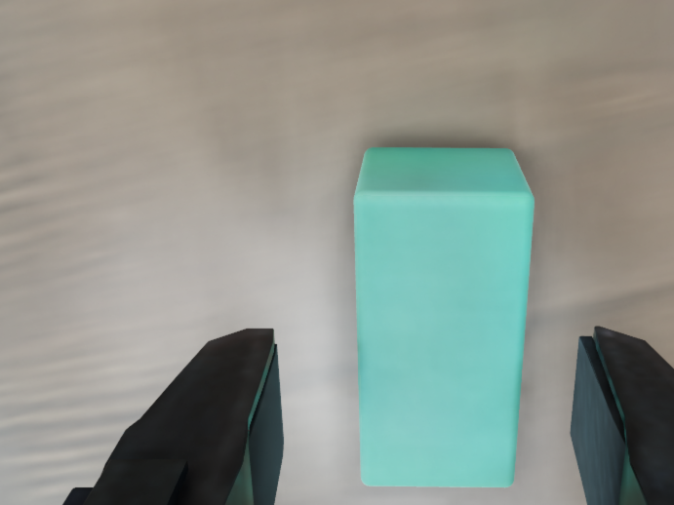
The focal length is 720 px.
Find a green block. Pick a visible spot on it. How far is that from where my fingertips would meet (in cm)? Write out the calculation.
Where the fingertips would meet: at (428, 394), depth ≈ 12.6 cm
Green block: at (426, 279), depth ≈ 12.3 cm
Ahead = object depth − fingertip depth = 12.3 − 12.6 = -0.3 cm
Right of the fingertips ≈ 0.0 cm
Down from the fingertips ≈ -2.0 cm
Total distance = √(ahead² + right² + down²) = √((-0.3)² + 0.0² + (-2.0)²) = 2.0 cm
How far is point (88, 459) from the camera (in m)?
0.17
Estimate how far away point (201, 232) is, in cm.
15.3
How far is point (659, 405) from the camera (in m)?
0.10
